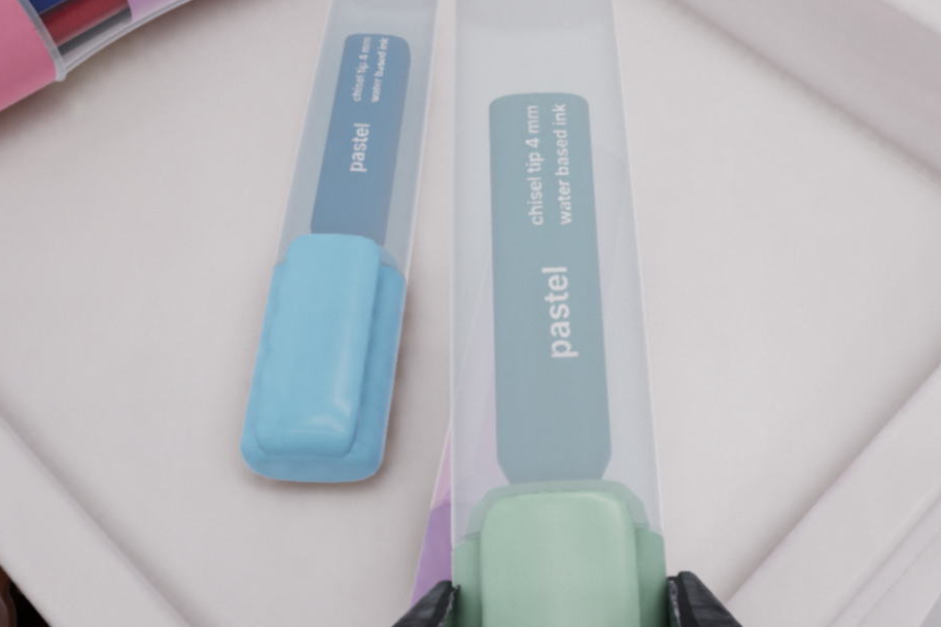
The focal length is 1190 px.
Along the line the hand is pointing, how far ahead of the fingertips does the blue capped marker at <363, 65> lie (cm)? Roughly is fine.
14 centimetres
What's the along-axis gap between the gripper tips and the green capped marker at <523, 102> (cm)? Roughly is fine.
5 centimetres
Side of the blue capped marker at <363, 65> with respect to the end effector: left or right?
Left
